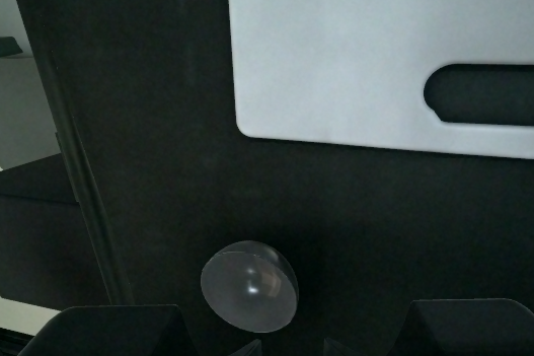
1. How wide do my fingers need to spread to hold the dark gray bowl at 247,293 in inches? Leave out the unit.
2.5
2. Give me the range from the camera to the dark gray bowl at 247,293. Measure in inches. Leave out the unit.
8.6
